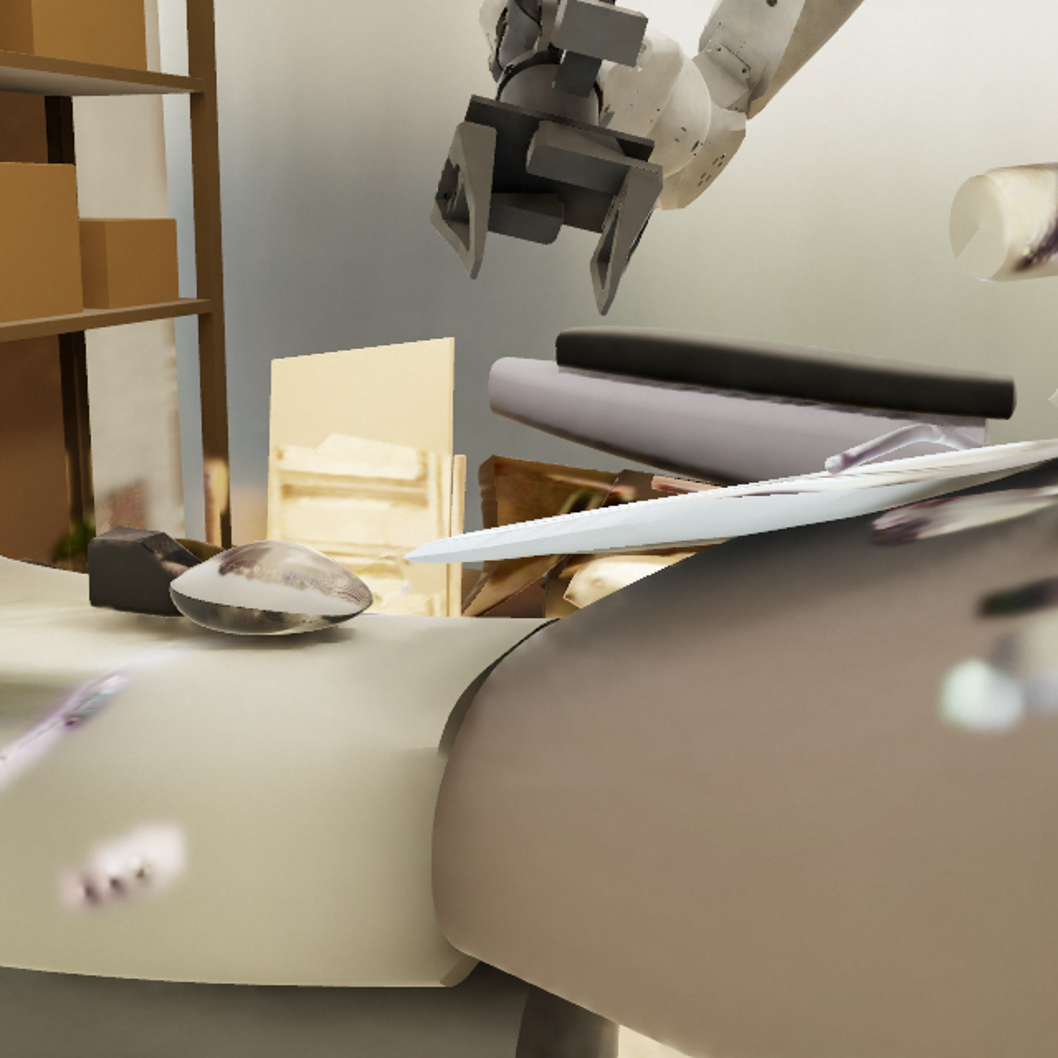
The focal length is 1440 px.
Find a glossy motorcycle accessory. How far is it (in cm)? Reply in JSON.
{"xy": [280, 572], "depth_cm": 68.4}
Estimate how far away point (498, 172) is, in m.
0.796
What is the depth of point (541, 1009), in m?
0.634
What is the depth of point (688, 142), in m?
1.089
